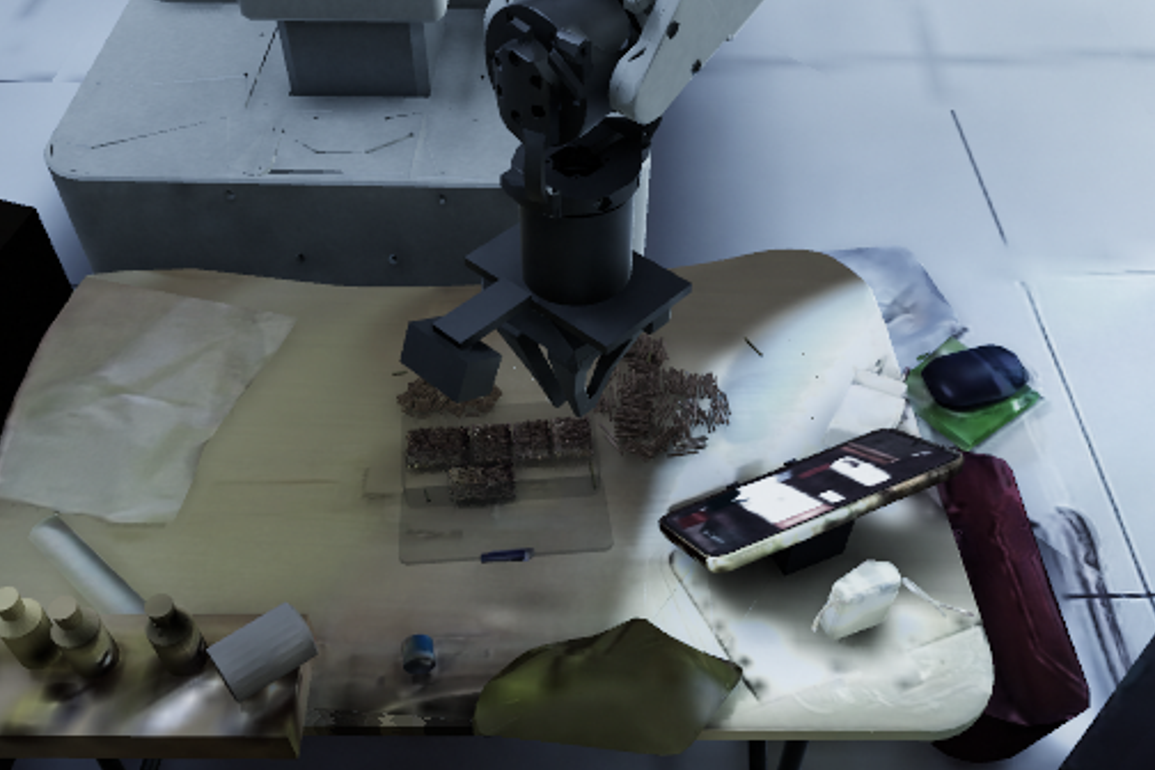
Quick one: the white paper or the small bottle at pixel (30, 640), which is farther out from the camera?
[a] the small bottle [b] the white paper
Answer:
[b] the white paper
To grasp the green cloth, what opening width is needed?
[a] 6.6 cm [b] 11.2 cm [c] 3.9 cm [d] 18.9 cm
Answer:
[a] 6.6 cm
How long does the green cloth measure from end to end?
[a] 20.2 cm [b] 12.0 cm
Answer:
[b] 12.0 cm
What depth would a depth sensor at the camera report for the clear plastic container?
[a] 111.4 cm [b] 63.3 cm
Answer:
[b] 63.3 cm
